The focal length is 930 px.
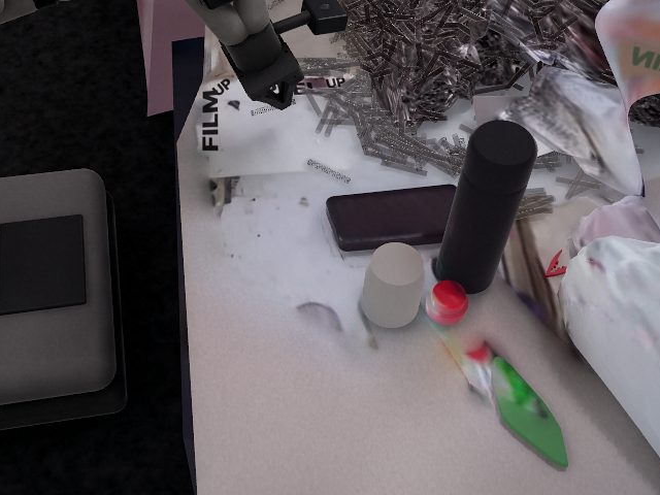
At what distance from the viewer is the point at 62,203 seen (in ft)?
5.690

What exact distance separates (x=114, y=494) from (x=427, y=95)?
92.4cm

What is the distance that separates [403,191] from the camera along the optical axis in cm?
108.6

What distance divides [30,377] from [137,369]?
0.268 m

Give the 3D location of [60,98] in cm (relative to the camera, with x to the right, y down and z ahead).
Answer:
(-63.5, -35.1, 218.0)

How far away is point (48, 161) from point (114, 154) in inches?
5.70

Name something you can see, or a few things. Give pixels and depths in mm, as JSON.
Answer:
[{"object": "black thermos bottle", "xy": [466, 257], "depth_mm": 972}, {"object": "jar", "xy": [395, 301], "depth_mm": 949}]

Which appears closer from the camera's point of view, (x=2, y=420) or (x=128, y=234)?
(x=2, y=420)

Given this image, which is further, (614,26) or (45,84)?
(45,84)

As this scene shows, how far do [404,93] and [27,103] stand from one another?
131.7 cm

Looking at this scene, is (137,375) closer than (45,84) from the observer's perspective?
Yes

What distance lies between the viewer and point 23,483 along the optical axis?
1.620m

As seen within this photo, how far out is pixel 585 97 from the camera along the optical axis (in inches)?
44.66

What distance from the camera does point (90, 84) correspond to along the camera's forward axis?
2213 millimetres

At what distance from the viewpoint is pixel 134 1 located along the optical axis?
239.9cm

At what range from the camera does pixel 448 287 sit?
997 millimetres

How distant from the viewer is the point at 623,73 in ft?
3.495

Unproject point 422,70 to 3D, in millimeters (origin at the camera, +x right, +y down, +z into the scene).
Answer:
(112, -214, 1123)
